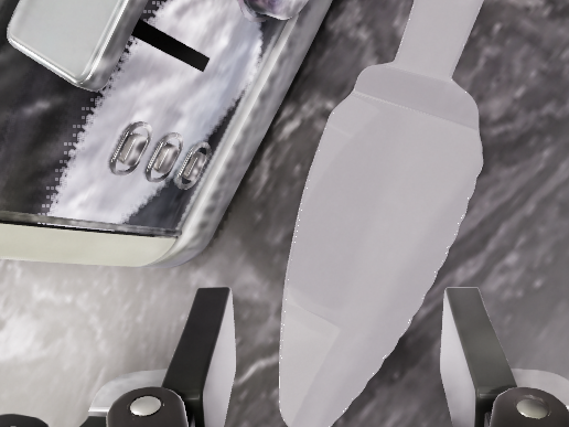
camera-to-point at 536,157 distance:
241 mm
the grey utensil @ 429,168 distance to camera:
250 mm
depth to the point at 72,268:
303 mm
